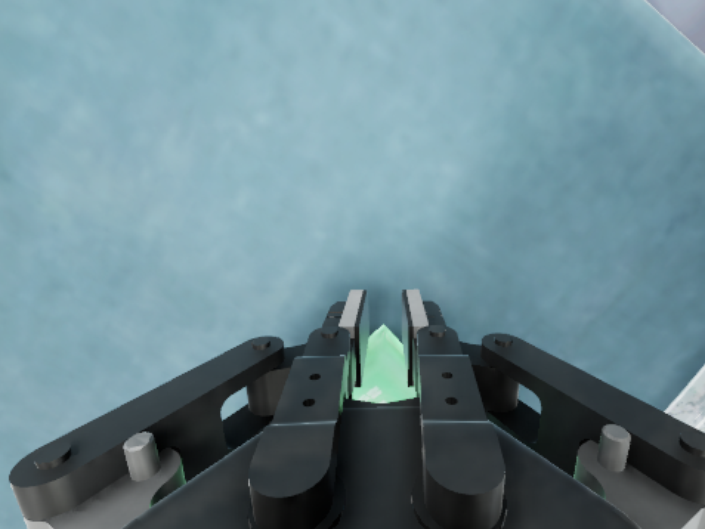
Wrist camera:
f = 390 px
The TCP must translate sideways to align with the surface at 186,231, by 8.4 cm left.
The surface at 396,25 sits 11.0 cm from the gripper's fingertips.
Centering the claw on the surface at 562,61 means moving it 6.9 cm right and 9.6 cm up.
Only counting the approach direction, the surface at 186,231 is forward of the fingertip plane by 2.3 cm.
